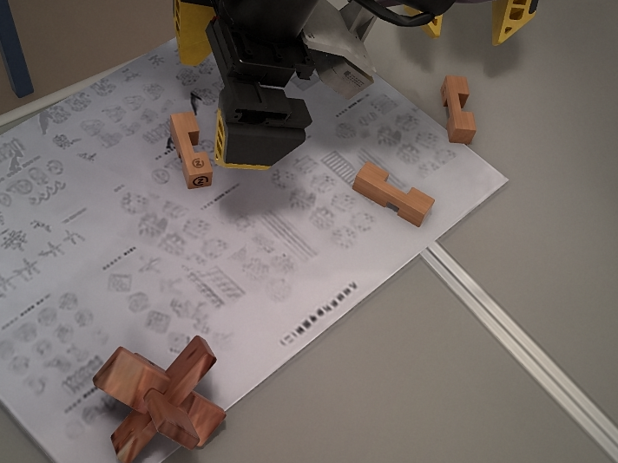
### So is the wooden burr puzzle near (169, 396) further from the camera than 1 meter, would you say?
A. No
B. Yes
A

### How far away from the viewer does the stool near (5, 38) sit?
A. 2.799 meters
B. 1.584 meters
B

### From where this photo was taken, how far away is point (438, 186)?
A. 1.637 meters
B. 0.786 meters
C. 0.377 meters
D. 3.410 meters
B

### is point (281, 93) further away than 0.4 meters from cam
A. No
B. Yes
B

